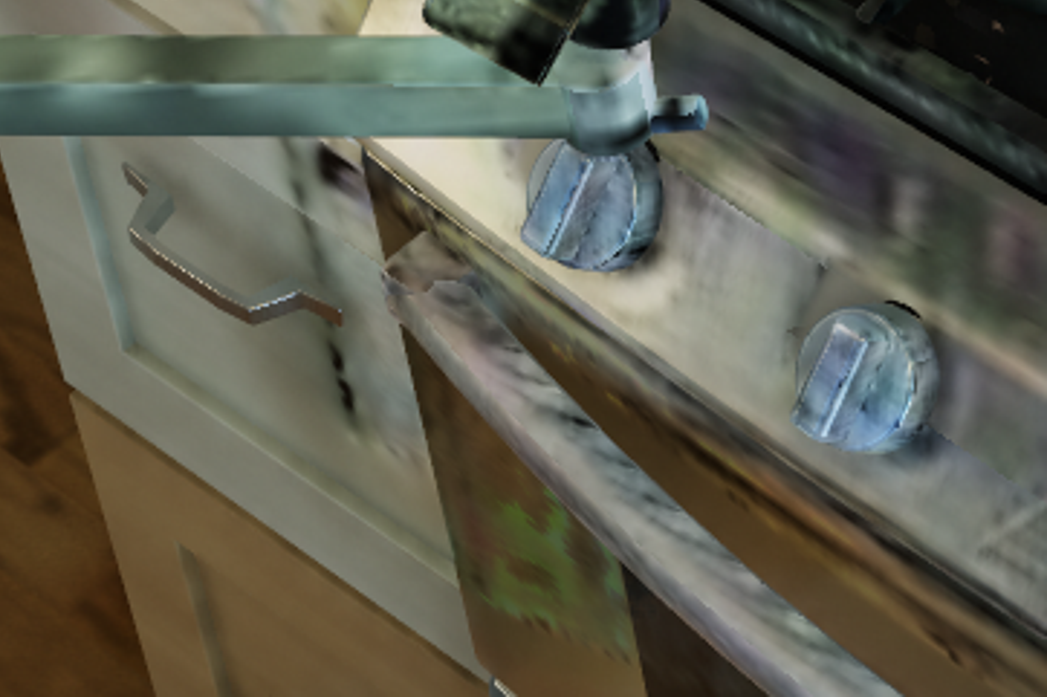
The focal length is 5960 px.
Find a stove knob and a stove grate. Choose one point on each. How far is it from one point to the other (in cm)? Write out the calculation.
Stove knob: at (895, 377), depth ≈ 186.0 cm
Stove grate: at (811, 18), depth ≈ 196.1 cm
Offset in the image plane ≈ 11.5 cm
Depth offset = 196.1 − 186.0 = 10.1 cm
Straight-line distance = √(offset in the image plane² + depth offset²) = √(11.5² + 10.1²) = 15.3 cm
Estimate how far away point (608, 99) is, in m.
1.576
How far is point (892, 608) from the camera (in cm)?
192.5
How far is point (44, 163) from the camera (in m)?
2.472
